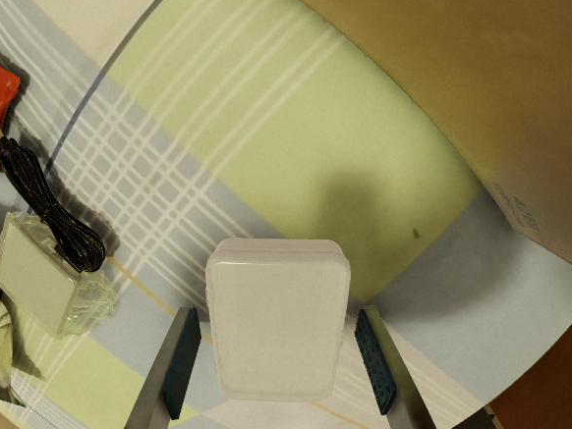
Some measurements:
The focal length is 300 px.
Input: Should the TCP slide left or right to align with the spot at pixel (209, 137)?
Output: Left
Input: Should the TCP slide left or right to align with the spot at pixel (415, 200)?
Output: Right
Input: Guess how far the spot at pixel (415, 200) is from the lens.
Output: Roughly 128 mm
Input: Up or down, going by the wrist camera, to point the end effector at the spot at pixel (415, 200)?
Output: Up
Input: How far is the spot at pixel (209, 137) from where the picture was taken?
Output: Roughly 126 mm
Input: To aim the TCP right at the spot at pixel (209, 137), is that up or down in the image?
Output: Up
